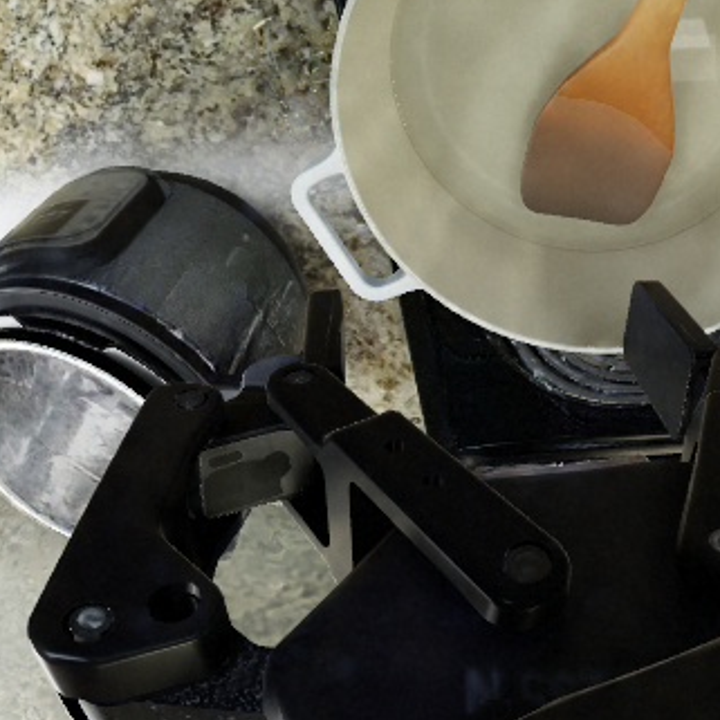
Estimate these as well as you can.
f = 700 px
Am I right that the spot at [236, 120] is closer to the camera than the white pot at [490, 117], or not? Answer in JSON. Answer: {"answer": false}
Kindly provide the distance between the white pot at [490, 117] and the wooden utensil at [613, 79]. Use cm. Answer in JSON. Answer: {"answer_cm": 7.2}
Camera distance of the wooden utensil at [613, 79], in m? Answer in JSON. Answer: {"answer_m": 0.319}
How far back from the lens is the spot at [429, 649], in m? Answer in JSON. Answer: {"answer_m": 0.072}
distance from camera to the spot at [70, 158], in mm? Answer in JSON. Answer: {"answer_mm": 527}
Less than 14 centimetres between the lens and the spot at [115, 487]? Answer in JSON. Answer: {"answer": true}
